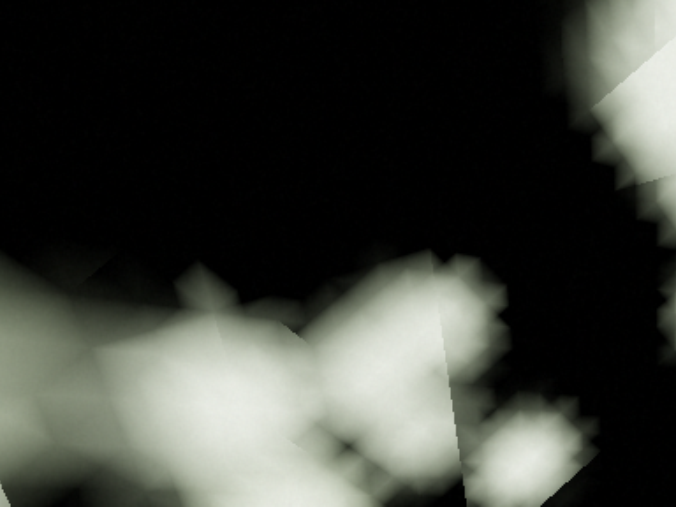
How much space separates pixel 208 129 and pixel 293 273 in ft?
0.503

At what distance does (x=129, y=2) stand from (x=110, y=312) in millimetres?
257

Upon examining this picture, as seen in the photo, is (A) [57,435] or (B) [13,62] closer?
(B) [13,62]

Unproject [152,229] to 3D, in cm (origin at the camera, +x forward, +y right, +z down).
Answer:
(55.6, -15.9, -2.0)

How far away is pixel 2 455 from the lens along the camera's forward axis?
1.900 feet

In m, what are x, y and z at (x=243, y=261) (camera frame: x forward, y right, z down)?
(0.589, -0.086, 0.007)

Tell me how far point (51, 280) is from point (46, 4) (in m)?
0.218

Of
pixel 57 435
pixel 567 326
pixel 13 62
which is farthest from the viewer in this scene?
pixel 567 326

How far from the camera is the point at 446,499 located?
748 millimetres

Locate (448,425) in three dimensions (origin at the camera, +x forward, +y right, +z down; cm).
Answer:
(71.6, 12.3, 19.2)

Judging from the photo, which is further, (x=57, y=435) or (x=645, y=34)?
(x=645, y=34)

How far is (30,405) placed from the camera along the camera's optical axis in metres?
0.573

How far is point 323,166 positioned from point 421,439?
0.330 m

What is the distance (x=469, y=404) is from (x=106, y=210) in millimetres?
433

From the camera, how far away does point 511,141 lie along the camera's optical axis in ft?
2.070

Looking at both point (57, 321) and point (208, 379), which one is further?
point (208, 379)

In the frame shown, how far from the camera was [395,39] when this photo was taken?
0.566 m

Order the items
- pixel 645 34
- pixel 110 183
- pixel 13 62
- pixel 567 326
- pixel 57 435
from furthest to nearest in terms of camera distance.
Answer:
pixel 567 326 > pixel 645 34 > pixel 57 435 > pixel 110 183 > pixel 13 62

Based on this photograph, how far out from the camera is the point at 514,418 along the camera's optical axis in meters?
0.742

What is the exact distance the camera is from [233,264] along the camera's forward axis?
58.7cm

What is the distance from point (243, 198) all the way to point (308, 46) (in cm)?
14.2

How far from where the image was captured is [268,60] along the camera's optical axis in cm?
54.1

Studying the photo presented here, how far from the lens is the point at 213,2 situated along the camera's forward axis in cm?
51.6
